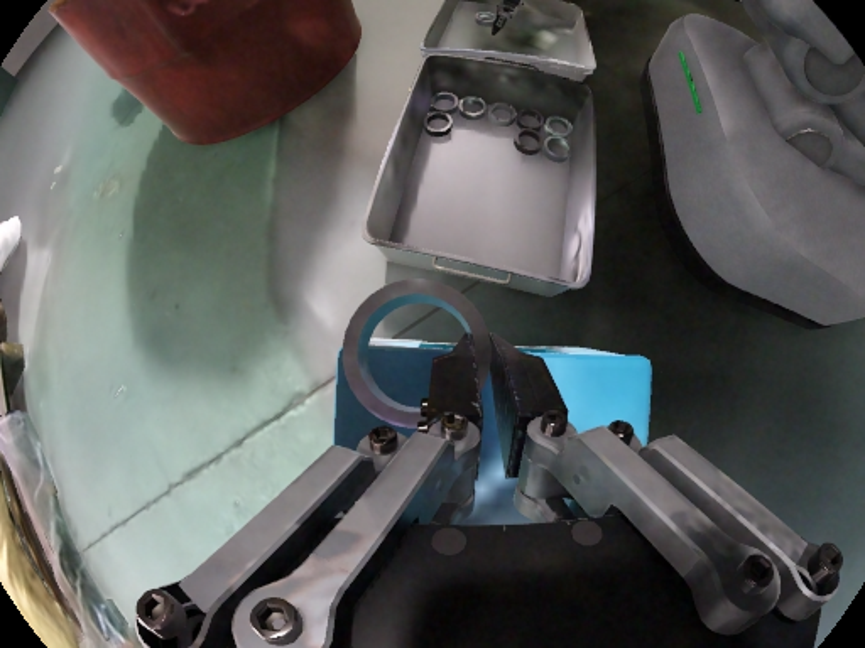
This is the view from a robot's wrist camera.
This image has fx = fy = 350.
[request] I need to know whether the grey metal tray at (514, 240) is less than 300 mm from the hand's fingertips. Write 1 for yes and 0 for no.
[reply] 0
